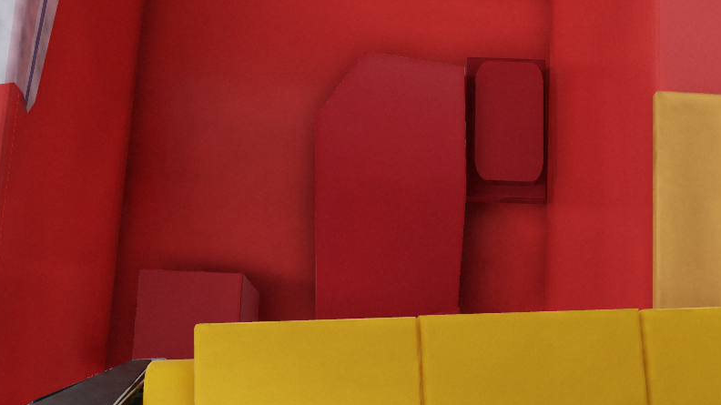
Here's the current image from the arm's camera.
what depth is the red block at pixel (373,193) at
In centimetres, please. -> 21.0 centimetres
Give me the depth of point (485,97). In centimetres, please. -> 22.0 centimetres
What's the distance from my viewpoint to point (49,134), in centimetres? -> 17.8 centimetres
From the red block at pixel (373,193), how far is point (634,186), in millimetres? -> 59 millimetres
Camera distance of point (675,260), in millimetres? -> 151 millimetres
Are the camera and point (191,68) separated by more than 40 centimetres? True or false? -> False
